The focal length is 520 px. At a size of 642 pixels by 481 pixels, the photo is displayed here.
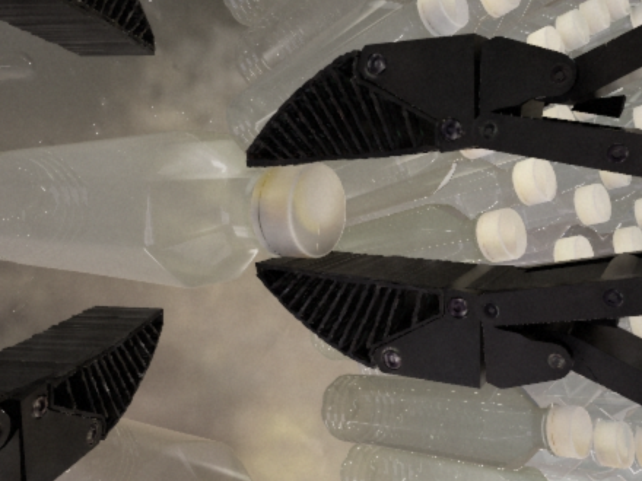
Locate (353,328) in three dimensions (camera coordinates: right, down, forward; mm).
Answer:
(9, 25, 145)

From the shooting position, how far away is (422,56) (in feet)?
0.38

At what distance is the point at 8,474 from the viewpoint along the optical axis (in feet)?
0.37

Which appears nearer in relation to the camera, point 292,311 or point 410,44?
point 410,44

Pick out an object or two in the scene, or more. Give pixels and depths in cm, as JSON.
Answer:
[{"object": "bottle", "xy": [146, 194], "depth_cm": 16.5}]

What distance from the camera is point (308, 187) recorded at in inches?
6.00

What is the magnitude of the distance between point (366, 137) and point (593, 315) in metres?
0.07

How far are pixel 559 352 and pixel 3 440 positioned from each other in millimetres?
119

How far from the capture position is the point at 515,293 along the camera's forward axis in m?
0.11

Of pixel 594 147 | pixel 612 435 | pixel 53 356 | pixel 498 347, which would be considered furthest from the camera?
pixel 612 435

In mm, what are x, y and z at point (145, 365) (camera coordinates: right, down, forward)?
(-56, 40, 172)

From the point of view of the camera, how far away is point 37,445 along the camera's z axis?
12.2 cm

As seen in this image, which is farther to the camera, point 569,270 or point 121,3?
point 121,3

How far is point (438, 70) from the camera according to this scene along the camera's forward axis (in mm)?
114

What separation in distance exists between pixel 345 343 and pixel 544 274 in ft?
0.18

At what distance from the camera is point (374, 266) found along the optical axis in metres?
0.15

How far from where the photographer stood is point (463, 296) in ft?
0.40
